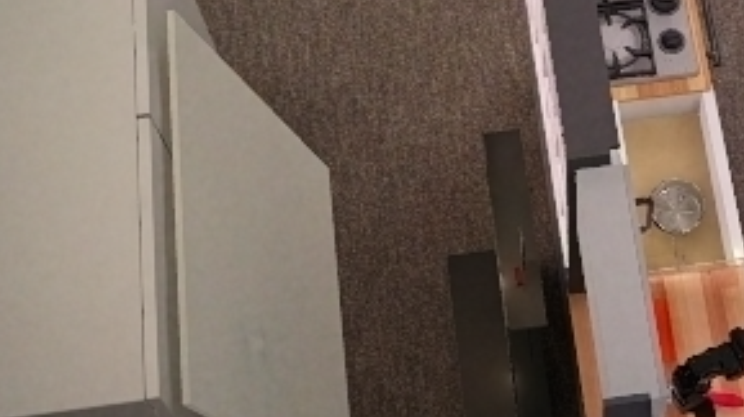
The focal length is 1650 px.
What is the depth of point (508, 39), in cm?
339.3
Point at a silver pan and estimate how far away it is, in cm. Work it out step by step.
Location: (678, 202)
Edges: (656, 185), (697, 226)
Size in the image = √((697 - 656)² + (226 - 185)²) = 58 px
Physical size ≈ 9.6 cm
Distance = focal length × physical size / size in the image = 1650 × 9.6 / 58 = 273.1 cm
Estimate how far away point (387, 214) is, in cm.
322.2
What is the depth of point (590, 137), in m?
2.148
